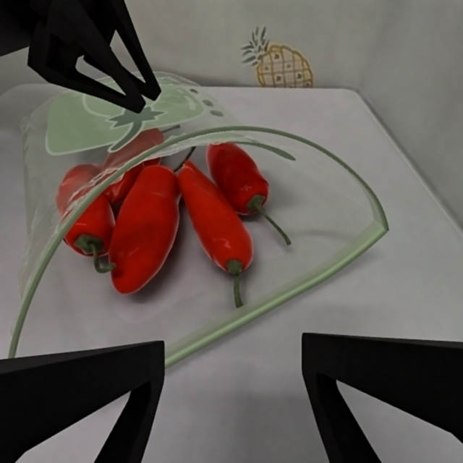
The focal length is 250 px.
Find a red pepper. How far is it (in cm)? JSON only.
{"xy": [133, 259], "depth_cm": 15.8}
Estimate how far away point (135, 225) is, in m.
0.170
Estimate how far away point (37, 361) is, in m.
0.037
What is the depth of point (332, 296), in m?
0.187
